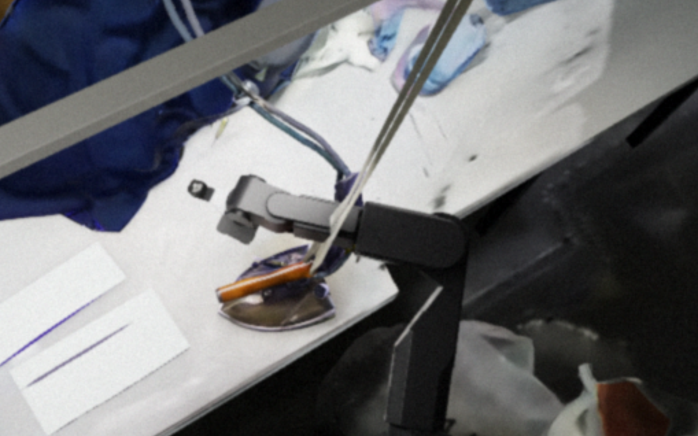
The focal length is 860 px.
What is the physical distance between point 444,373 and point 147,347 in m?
0.560

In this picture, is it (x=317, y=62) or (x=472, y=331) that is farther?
(x=472, y=331)

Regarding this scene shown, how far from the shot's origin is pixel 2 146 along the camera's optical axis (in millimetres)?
968

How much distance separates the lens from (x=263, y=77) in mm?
1714

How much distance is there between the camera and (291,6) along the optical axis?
3.677 feet

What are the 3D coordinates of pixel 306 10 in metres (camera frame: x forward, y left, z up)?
(1.122, 0.057, 0.272)

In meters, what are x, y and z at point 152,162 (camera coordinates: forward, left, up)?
(1.622, 0.378, 0.107)

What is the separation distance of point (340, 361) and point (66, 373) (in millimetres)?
782

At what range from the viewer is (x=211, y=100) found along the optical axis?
167.0 cm

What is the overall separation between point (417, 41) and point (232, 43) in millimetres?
939

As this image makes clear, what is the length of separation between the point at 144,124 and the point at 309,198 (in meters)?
0.417

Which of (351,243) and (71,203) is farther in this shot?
(71,203)

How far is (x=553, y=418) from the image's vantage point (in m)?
1.916

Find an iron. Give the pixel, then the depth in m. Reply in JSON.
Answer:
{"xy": [263, 292], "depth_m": 1.589}

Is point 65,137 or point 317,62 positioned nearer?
point 65,137

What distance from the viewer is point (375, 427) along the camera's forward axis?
2.150 meters

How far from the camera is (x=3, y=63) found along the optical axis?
5.167 ft

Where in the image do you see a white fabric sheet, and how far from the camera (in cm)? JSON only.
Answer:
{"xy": [119, 359], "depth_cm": 153.8}

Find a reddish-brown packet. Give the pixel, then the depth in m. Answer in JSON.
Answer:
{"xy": [623, 412], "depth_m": 1.886}

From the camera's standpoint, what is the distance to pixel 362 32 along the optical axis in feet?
6.355
